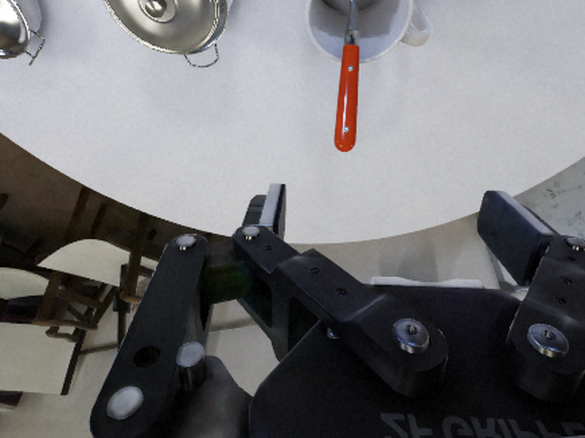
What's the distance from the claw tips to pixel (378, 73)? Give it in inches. 11.2 in
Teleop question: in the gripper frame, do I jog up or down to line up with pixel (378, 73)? up
